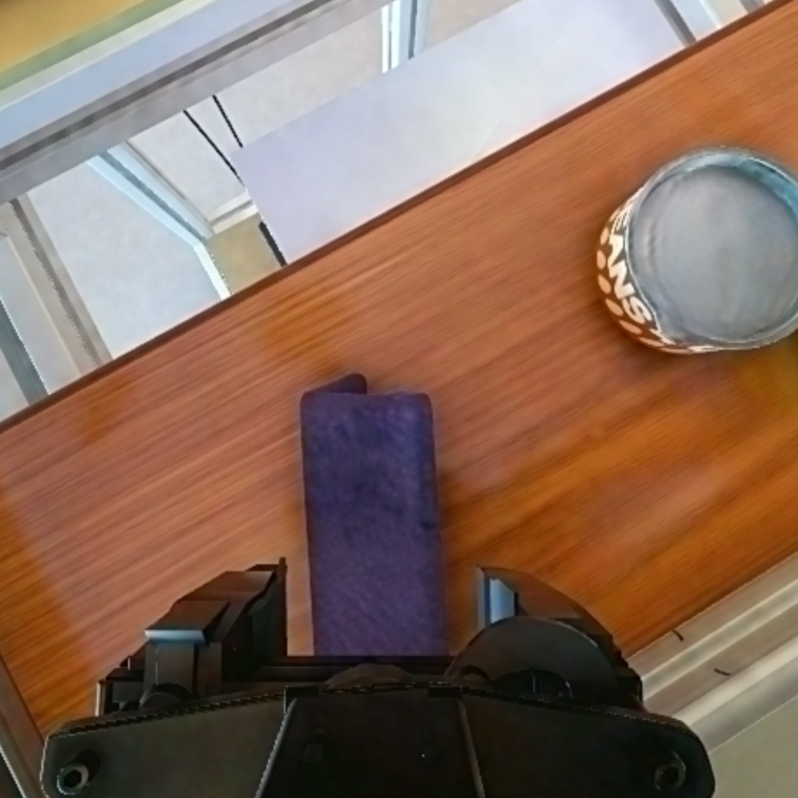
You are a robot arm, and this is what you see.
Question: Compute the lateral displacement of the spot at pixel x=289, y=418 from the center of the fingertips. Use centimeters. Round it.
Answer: left 4 cm

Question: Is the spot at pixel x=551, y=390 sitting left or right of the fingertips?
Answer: right

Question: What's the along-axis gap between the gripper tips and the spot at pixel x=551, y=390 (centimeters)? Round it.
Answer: 5 cm

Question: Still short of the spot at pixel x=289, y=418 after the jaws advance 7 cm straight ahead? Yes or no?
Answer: no

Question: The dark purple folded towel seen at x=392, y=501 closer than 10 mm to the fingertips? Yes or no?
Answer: no

